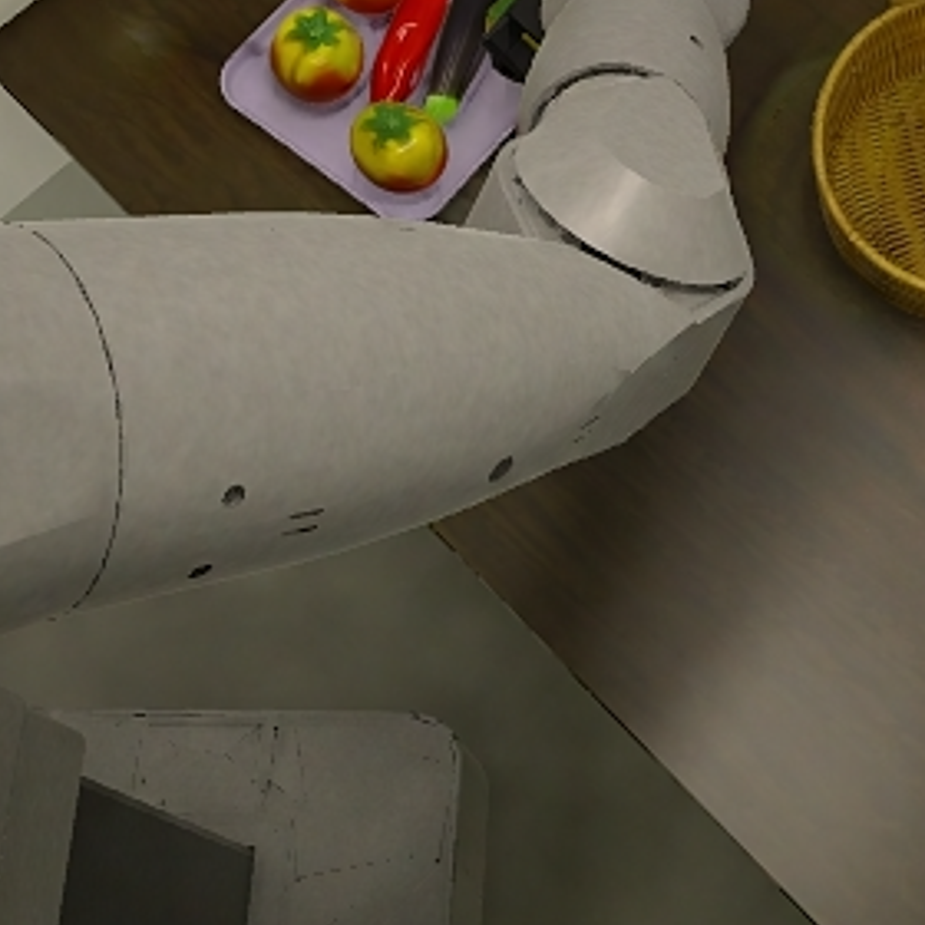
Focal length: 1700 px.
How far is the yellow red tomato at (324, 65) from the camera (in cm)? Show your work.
Actual span ≈ 7.0 cm
Edges: (282, 23), (349, 90)
Span in the image = √((349 - 282)² + (90 - 23)²) = 95 px
Depth = focal length × actual span / span in the image = 1700 × 7.0 / 95 = 125.3 cm
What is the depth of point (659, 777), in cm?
182.0
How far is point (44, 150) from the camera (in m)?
1.517
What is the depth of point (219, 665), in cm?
190.0
